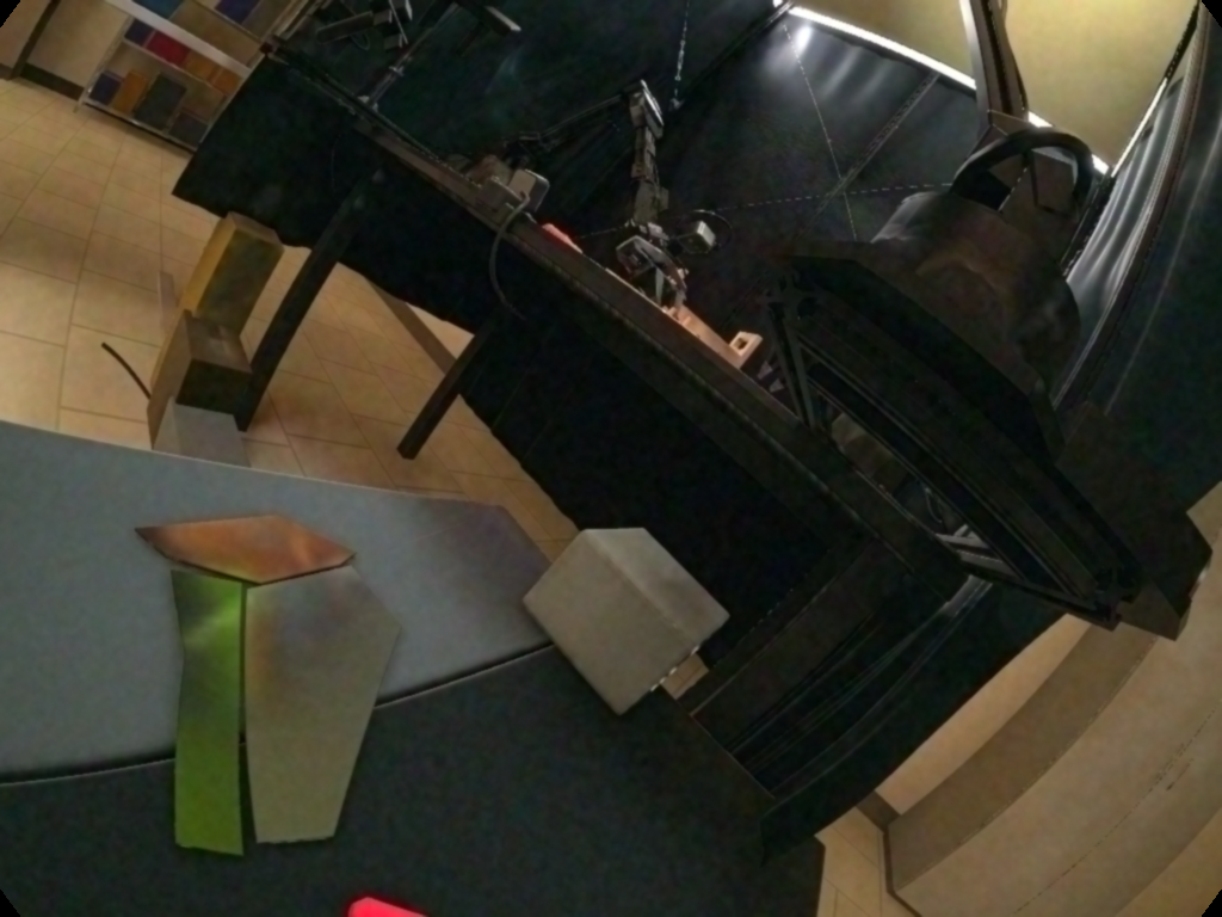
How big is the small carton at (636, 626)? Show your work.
Real size ≈ 12.0 cm
Endpoints: (565, 550), (676, 668)
Size in the image = √((676 - 565)² + (668 - 550)²) = 162 px
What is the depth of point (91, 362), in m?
0.72
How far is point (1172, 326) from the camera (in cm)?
22.8
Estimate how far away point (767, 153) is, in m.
1.22
